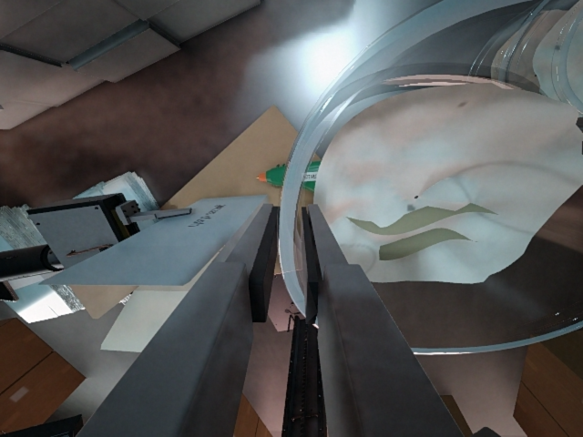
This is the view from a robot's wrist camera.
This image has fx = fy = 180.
How far away from the viewer does the spot at pixel (x=209, y=210) sit? Answer in metres. Tell me briefly. Looks like 0.299 m.
Can you tell me which is farther away, the spot at pixel (x=96, y=135) or the spot at pixel (x=357, y=19)? Tell me briefly. The spot at pixel (x=96, y=135) is deeper.
Roughly how far is the grey-white box located at (x=107, y=63) from the spot at pixel (x=357, y=19) in the actual scene? Answer in metres. Tell me briefly. It comes to 0.360 m.
Taking 0.07 m as the threshold, is the spot at pixel (x=481, y=436) beyond it from the camera? Answer yes or no. yes
Would you say the spot at pixel (x=297, y=430) is behind the grey-white box located at (x=107, y=63), depth-wise, from the camera's view? Answer yes or no. yes
Report the point-to-point distance between the spot at pixel (x=297, y=430) and the spot at pixel (x=259, y=170). Answer in metres. Tell me briefly. Straight line: 0.834 m.
